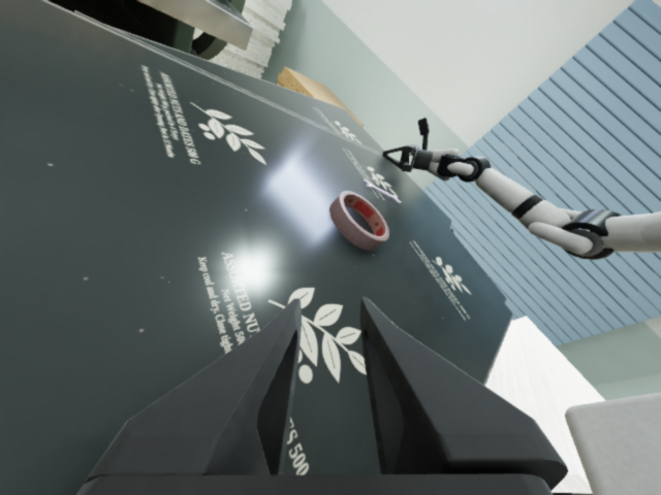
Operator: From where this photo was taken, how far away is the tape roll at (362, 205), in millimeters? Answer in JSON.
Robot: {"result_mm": 372}
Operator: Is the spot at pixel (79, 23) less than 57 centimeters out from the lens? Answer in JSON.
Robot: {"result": true}
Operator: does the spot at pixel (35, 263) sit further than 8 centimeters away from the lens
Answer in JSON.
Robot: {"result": true}
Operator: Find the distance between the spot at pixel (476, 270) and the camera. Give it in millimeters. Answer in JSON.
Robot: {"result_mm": 594}
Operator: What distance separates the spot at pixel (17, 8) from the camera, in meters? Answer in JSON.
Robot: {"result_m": 0.211}
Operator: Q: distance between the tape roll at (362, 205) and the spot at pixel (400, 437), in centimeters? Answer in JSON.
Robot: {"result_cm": 32.2}
